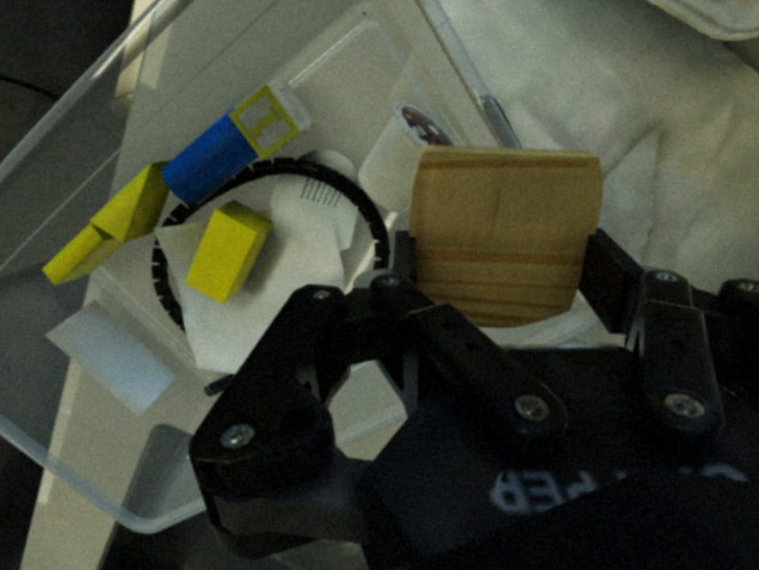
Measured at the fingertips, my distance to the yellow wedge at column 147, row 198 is 22.8 centimetres.
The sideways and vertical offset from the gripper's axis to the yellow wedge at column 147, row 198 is 19.6 centimetres left and 1.9 centimetres down.
